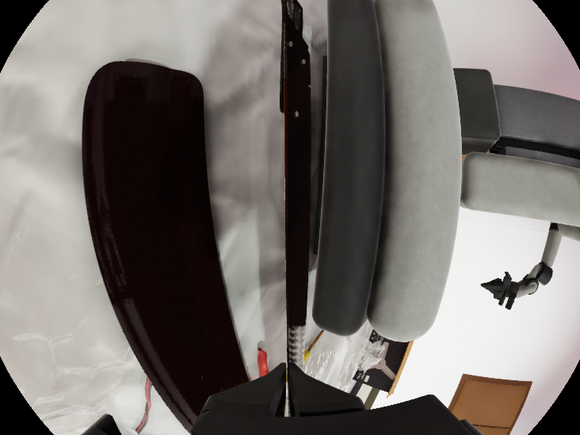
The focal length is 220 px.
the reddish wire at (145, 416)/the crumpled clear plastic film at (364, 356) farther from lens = The crumpled clear plastic film.
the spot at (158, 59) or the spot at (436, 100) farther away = The spot at (436, 100).
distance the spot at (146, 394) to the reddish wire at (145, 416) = 3.7 cm.
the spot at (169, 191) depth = 15.3 cm.
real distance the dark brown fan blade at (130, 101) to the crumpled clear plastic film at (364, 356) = 86.8 cm.
